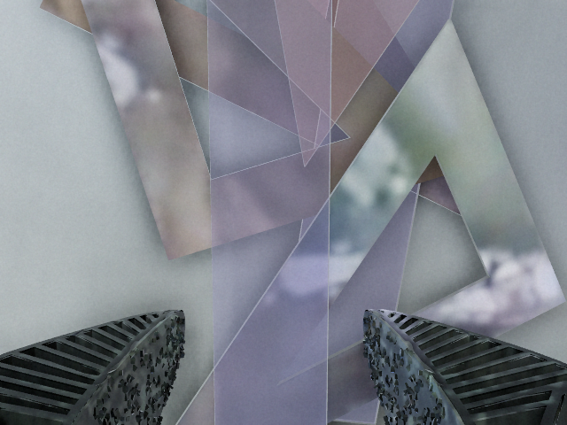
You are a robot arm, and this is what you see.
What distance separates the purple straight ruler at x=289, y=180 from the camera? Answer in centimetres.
14.3 cm
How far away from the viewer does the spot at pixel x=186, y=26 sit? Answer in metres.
0.145 m
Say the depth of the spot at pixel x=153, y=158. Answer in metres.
0.143 m
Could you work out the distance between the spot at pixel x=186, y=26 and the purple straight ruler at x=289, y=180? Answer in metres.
0.044 m
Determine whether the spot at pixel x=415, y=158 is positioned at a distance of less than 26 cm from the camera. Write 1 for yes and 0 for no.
1
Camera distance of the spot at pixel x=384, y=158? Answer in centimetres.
14.5 cm
